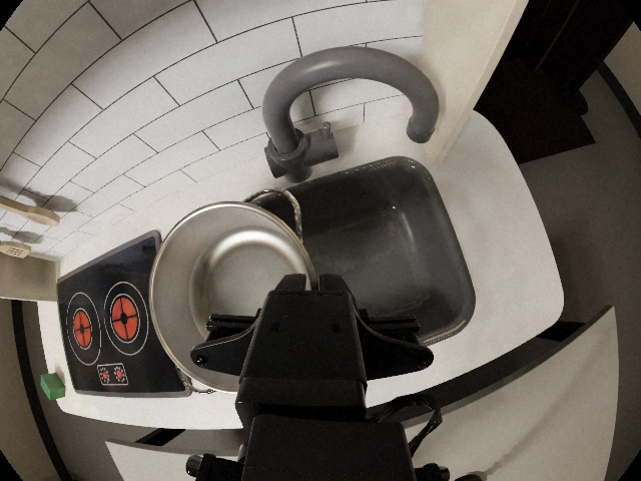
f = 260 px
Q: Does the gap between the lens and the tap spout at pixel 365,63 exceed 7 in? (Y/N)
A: N
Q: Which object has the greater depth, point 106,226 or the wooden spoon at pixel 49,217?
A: point 106,226
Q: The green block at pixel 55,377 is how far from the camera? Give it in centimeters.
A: 24.3 cm
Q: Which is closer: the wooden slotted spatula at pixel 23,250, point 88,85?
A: point 88,85
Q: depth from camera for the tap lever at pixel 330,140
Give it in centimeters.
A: 21.6 cm
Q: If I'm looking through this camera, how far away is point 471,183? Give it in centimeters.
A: 23.3 cm
